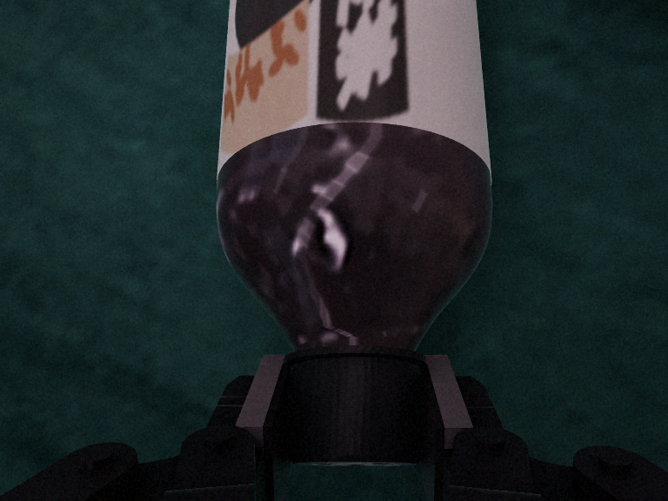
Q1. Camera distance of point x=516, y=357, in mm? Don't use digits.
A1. two hundred twenty-nine millimetres

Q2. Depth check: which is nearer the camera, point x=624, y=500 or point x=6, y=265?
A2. point x=624, y=500

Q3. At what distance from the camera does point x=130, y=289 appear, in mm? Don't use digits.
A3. two hundred thirty-five millimetres

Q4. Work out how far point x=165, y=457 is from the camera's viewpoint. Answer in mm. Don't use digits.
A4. two hundred thirty-two millimetres

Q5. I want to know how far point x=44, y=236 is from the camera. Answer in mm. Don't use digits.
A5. two hundred thirty-six millimetres

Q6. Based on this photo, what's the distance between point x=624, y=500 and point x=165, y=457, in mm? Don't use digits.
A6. one hundred seventy-four millimetres

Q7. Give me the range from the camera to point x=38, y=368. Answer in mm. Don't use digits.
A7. two hundred thirty-five millimetres

